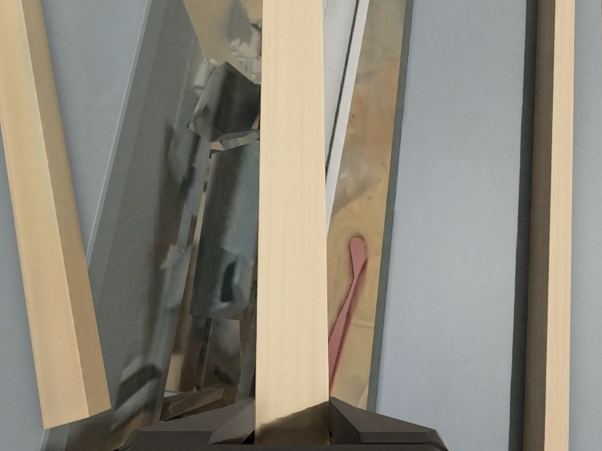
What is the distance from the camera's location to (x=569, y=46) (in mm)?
284

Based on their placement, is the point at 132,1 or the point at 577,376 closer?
the point at 577,376

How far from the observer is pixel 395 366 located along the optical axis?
26.2 centimetres

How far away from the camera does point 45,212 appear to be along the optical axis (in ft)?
0.836

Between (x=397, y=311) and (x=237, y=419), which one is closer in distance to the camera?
(x=237, y=419)

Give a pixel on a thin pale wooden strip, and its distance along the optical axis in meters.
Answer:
(548,227), 0.258 meters

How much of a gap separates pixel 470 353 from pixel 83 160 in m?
0.268

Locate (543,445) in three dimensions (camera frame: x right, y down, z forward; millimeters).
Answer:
(125, 114, 231)

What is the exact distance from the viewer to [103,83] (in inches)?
12.01

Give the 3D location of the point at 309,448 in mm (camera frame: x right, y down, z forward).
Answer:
(2, 47, 94)

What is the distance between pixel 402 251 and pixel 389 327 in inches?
1.84

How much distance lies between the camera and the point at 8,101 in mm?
271

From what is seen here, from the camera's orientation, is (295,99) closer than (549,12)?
Yes

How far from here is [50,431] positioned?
0.262 m

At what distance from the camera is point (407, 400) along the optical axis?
25.8 cm

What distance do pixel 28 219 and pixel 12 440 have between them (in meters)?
0.124

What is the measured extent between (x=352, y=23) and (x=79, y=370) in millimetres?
241

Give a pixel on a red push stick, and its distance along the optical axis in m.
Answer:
(336, 335), 1.112 m

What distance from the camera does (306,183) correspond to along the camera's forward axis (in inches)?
7.00
